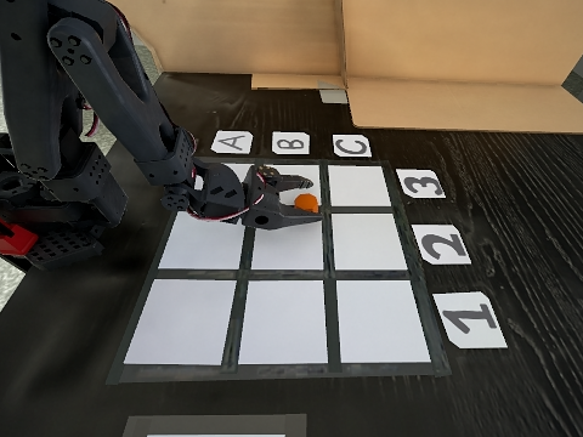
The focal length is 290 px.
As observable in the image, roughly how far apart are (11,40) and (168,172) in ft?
0.386

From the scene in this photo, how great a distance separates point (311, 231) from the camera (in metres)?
0.372

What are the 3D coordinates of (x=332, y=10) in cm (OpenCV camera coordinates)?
(8.3, -40.4, 55.4)

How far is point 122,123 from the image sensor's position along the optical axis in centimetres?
21.9

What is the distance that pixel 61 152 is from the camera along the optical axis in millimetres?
258

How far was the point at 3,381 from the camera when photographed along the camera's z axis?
27.9 cm

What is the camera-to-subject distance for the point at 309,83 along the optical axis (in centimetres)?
62.2

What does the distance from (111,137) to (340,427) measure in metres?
1.972

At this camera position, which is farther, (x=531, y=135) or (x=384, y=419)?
(x=531, y=135)

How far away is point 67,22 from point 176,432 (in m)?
0.298

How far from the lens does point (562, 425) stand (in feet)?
0.749

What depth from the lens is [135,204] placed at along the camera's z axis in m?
0.412

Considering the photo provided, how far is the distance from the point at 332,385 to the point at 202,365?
0.400ft

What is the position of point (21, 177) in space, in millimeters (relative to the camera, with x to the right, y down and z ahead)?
(-266, -40, 313)

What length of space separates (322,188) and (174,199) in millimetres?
211

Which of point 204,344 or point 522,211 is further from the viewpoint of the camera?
point 522,211

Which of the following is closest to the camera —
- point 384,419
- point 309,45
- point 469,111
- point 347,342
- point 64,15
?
point 64,15

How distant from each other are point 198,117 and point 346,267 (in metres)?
0.401

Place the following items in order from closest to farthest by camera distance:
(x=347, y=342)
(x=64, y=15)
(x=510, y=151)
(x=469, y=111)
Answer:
(x=64, y=15) → (x=347, y=342) → (x=510, y=151) → (x=469, y=111)

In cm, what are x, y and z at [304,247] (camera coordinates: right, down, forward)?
(1.9, 3.6, 35.6)

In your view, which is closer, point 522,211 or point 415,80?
point 522,211

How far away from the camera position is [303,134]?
1.668 feet

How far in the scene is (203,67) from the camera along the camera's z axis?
656mm
